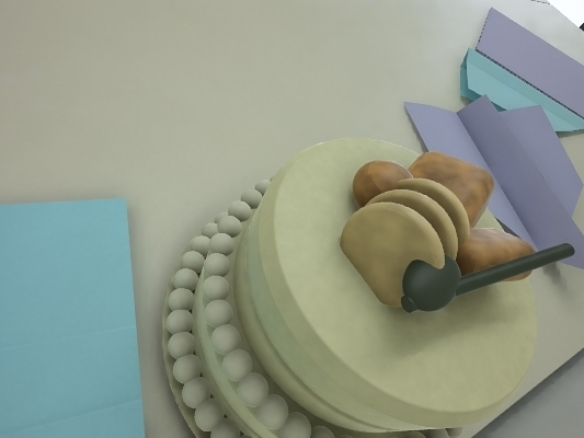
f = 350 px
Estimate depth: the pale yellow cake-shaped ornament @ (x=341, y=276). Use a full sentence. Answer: The camera sees the pale yellow cake-shaped ornament @ (x=341, y=276) at a depth of 7.4 cm.
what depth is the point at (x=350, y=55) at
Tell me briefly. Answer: The scene depth at the point at (x=350, y=55) is 26.3 cm.
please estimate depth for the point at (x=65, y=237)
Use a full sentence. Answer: The distance from the camera to the point at (x=65, y=237) is 11.7 cm.
